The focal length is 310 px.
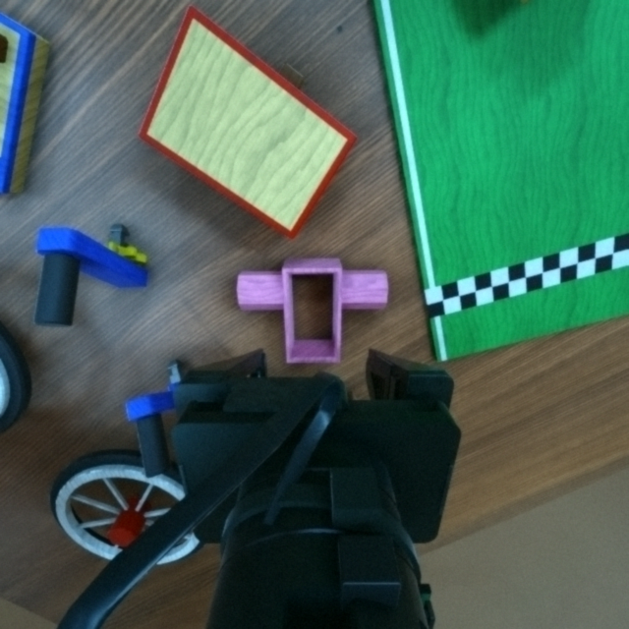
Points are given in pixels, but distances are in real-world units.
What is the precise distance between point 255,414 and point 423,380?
0.07 meters

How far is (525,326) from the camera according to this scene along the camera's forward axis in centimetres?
24.9

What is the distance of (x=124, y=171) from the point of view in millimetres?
209

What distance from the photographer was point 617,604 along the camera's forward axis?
0.25m

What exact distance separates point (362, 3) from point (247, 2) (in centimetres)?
6.6

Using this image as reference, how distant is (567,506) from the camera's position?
1.058ft

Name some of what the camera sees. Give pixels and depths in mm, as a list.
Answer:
- rectangular block (218, 141): 159 mm
- big wheel (136, 522): 267 mm
- crank (154, 438): 205 mm

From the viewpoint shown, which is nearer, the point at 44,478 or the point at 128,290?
the point at 128,290

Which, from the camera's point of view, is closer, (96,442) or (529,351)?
(529,351)

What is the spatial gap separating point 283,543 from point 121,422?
0.28 m

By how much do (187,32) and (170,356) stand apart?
0.22 m

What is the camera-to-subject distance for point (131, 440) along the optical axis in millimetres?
301

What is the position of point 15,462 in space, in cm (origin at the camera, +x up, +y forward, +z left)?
(-15.0, 31.2, 30.4)

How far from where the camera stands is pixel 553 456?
1.016 ft

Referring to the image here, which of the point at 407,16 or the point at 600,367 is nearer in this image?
the point at 407,16

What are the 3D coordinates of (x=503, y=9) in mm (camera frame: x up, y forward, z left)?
(172, 173, -107)

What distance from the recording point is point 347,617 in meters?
0.07

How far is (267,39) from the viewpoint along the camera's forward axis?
7.15 inches
